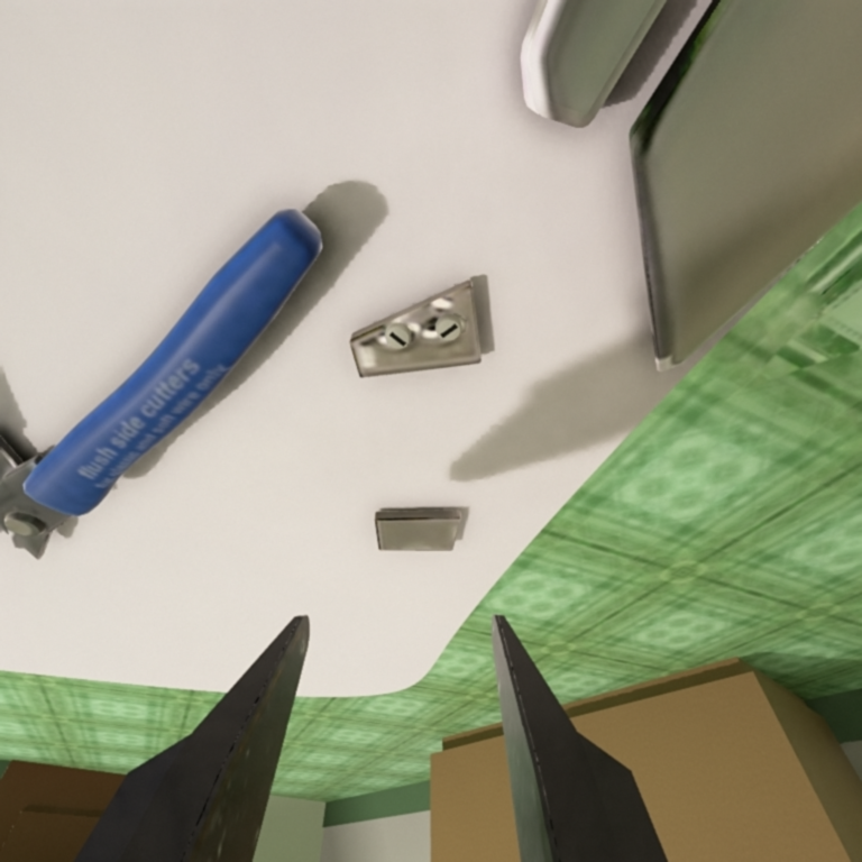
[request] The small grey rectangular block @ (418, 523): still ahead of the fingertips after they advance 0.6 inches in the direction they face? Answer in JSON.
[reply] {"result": true}
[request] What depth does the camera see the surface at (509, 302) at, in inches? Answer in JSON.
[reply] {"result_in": 3.0}
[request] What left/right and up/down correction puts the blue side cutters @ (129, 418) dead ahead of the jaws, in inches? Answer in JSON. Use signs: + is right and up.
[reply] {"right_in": -1.9, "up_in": 1.7}
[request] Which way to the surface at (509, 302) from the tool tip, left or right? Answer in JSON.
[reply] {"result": "right"}
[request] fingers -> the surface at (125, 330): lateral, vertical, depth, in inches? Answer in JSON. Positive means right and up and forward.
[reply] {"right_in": -2.0, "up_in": 2.2, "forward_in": 0.5}
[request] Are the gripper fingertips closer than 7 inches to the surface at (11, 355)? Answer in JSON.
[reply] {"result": true}
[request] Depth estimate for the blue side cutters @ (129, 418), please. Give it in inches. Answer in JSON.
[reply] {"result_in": 3.1}
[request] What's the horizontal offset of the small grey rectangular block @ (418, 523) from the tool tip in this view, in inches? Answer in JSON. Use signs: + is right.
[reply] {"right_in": 0.1}
